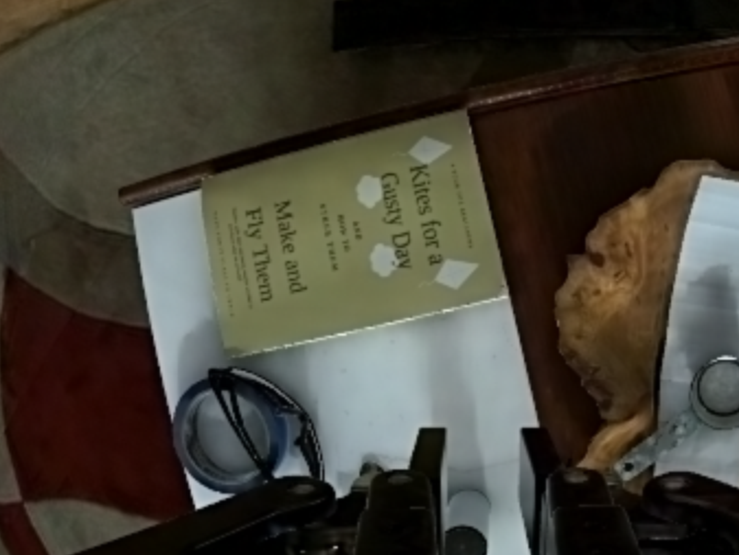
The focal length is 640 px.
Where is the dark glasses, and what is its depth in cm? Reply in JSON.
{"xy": [275, 398], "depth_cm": 43.9}
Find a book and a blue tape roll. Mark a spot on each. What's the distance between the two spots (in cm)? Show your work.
Book: at (404, 229), depth ~ 44.2 cm
Blue tape roll: at (253, 479), depth ~ 44.8 cm
Gap across the image ~ 22.4 cm
Depth gap = 44.8 - 44.2 = 0.6 cm
Straight-line distance = sqrt(gap across the image**2 + depth gap**2) = sqrt(22.4**2 + 0.6**2) = 22.4 cm
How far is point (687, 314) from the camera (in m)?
0.447
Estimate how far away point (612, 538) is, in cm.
8.2
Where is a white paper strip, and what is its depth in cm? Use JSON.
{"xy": [713, 244], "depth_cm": 43.9}
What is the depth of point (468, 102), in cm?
46.8
